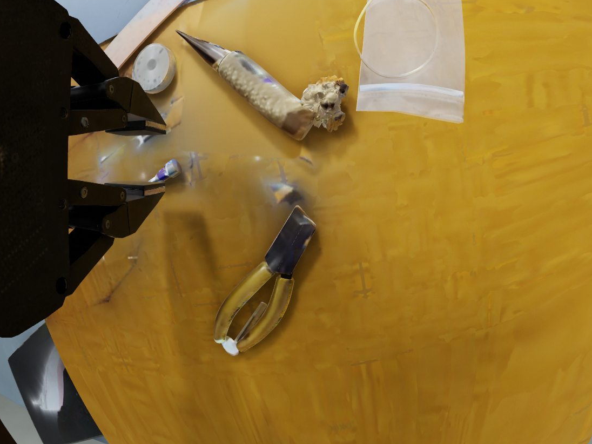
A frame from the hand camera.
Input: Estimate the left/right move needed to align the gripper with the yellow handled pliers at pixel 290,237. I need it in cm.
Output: Right by 7.9 cm
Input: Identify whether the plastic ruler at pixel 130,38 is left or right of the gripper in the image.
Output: Left
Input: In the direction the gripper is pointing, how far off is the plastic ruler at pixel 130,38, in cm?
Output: 3.3 cm
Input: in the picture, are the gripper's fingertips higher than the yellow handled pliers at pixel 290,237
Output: Yes
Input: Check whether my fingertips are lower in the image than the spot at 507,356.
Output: No
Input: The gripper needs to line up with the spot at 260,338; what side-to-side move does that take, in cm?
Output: Right by 6.0 cm
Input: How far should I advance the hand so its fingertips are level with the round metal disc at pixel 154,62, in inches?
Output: 1.1 in
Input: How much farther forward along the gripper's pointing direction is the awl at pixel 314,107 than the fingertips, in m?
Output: 0.021 m
